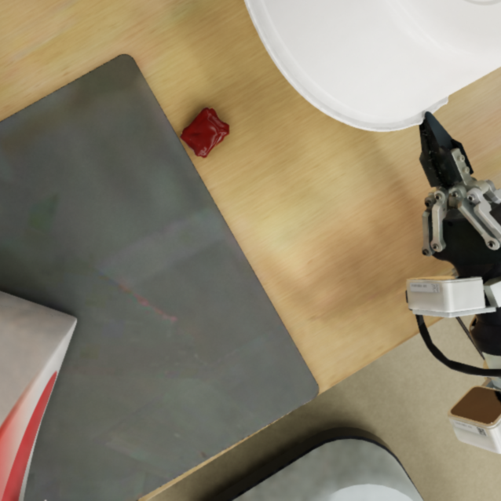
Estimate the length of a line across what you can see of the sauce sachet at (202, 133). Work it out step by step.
True size ≈ 4.0 cm
Edge pixels: (189, 148), (218, 118)
Size in pixels = sqrt((218 - 189)^2 + (148 - 118)^2) = 42 px
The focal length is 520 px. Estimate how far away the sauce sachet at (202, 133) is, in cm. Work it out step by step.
Depth = focal length * true size / size in pixels = 520 * 4.0 / 42 = 49.5 cm
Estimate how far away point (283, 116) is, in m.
0.527
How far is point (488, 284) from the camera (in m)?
0.401
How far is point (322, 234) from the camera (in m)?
0.535
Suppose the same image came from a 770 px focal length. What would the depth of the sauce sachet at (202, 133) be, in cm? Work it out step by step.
Depth = focal length * true size / size in pixels = 770 * 4.0 / 42 = 73.3 cm
